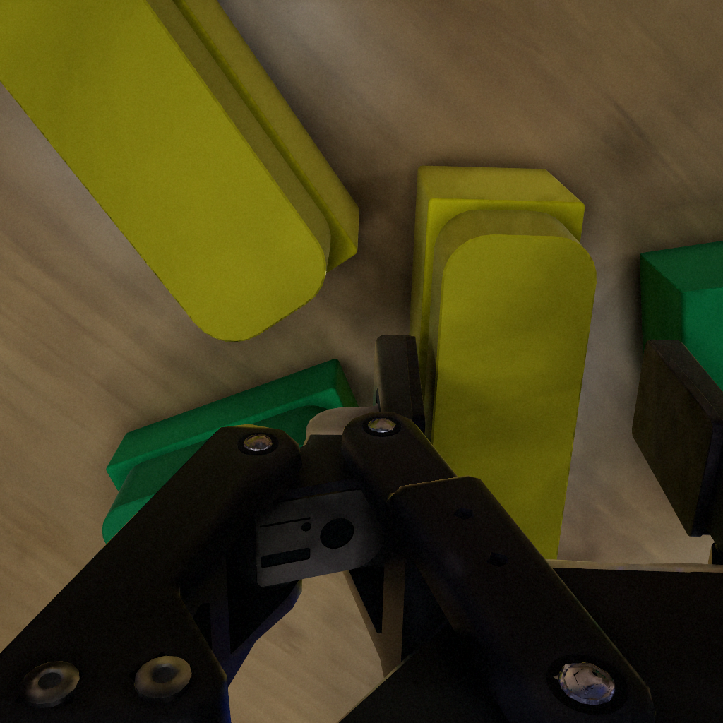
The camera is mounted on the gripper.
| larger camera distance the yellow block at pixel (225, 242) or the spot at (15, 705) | the yellow block at pixel (225, 242) |
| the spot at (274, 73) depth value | 19.2 cm |
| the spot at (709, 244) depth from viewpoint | 20.5 cm |
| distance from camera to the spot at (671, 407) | 15.1 cm |
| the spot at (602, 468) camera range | 23.2 cm |
